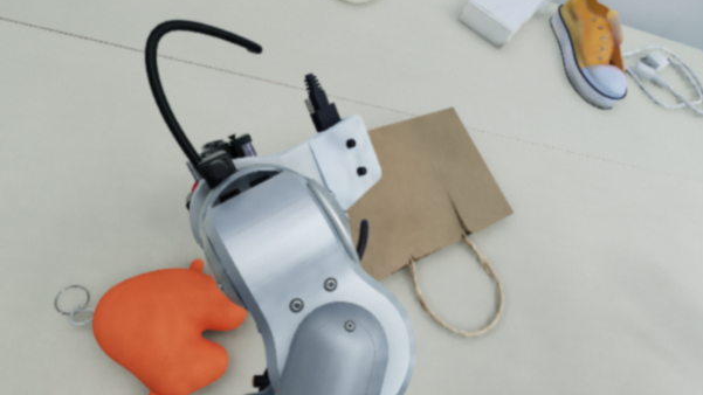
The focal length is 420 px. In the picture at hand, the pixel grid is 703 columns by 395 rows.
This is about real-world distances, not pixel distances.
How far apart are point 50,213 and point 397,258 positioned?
0.318 m

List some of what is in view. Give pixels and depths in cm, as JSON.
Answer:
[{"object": "white power cable", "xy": [654, 62], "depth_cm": 78.2}, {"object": "orange plush toy", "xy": [187, 300], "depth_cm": 32.8}, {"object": "yellow canvas shoe", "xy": [590, 55], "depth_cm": 69.1}, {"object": "white box", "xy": [497, 9], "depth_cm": 68.7}]

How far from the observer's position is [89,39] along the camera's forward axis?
487 mm

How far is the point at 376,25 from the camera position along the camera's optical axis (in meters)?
0.643

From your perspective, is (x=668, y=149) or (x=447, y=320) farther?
(x=668, y=149)

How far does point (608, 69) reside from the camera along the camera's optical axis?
26.70 inches

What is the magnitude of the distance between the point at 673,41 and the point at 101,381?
114.6 cm

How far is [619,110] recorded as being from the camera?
704 millimetres

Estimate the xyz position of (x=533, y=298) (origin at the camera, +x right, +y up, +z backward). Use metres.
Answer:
(0.202, -0.112, -0.468)

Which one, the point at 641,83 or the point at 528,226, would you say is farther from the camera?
the point at 641,83

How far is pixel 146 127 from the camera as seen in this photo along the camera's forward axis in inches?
17.58

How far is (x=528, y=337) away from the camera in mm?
441

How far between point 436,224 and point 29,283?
37.0 cm

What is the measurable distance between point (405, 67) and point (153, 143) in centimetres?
35.6

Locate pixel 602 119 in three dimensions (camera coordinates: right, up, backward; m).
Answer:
(0.405, 0.125, -0.677)

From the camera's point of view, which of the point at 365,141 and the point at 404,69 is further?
the point at 404,69

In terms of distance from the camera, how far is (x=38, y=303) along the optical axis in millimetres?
340

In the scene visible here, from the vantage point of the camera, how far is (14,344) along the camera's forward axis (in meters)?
0.322
